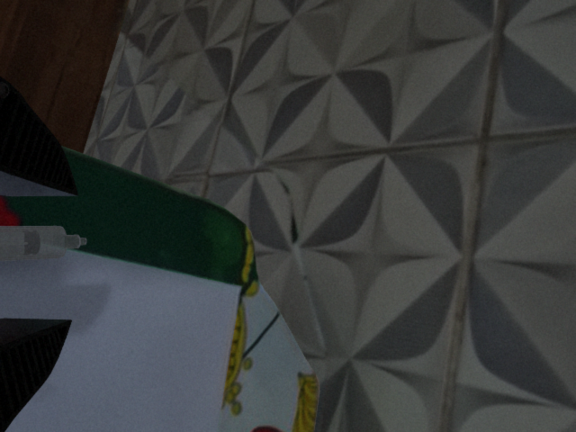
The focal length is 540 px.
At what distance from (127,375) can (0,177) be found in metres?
0.20

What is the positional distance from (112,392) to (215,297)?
3.45 inches

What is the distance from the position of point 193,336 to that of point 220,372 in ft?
0.11

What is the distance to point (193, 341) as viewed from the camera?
347 mm

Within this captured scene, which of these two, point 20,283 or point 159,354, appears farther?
point 159,354

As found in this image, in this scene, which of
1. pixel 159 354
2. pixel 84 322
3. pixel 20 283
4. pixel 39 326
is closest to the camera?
pixel 39 326

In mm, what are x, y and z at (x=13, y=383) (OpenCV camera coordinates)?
(-72, 44, 141)

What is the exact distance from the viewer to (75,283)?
29.3 cm

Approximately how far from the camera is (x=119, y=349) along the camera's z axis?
1.020 feet

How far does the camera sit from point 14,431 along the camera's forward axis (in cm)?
27.0

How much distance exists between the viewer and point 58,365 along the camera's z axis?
11.25 inches

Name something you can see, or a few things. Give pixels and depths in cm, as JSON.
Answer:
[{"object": "syringe", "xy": [47, 248], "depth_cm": 26.6}]

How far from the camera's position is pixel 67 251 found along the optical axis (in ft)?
0.95

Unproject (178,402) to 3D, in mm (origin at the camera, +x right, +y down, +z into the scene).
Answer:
(-69, 117, 339)

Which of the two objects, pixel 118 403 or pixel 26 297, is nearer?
pixel 26 297

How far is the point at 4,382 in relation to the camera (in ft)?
0.45

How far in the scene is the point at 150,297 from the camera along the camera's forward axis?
0.33 metres

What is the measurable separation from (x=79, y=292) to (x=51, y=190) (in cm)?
14.8
